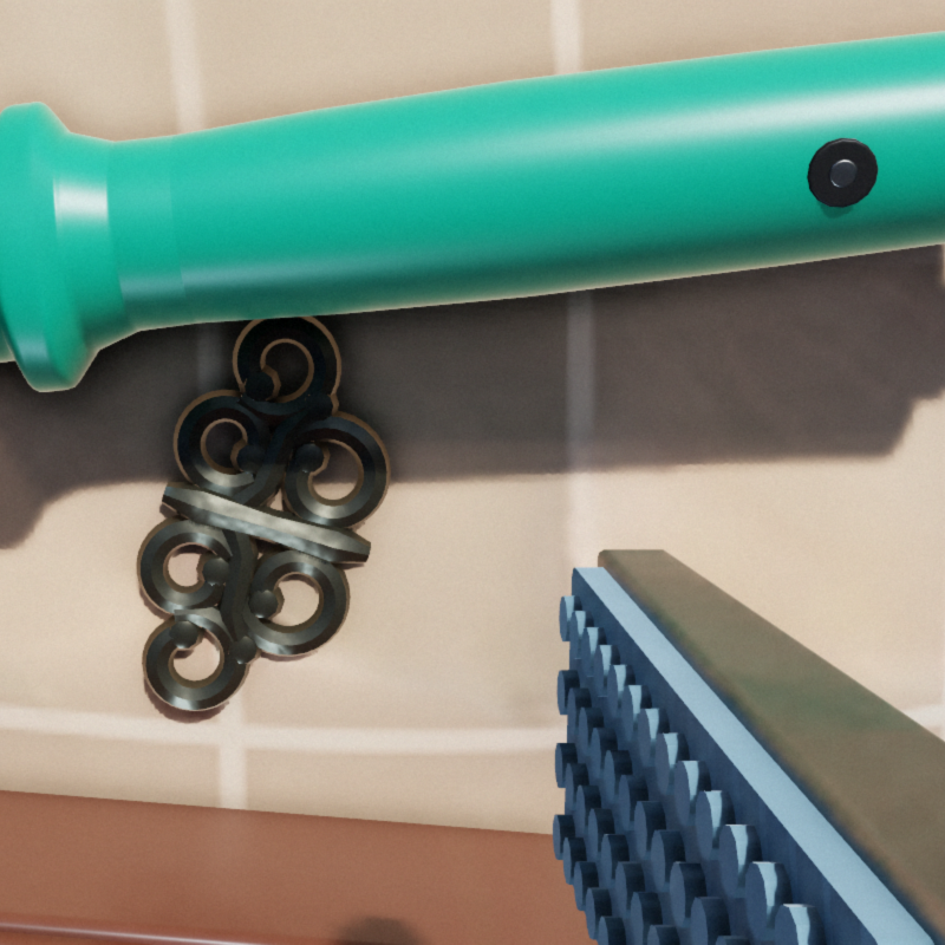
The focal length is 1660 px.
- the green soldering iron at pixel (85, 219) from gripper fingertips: 2.2 inches.
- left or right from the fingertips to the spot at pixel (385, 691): Right.
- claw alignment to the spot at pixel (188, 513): Left 0.2 inches, up 0.1 inches.
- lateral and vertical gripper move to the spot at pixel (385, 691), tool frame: Right 0.6 inches, down 0.7 inches.
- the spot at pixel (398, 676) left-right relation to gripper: Right.
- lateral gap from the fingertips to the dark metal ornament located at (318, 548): Right 0.3 inches.
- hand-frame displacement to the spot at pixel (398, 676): Right 0.7 inches, down 0.6 inches, forward 2.5 inches.
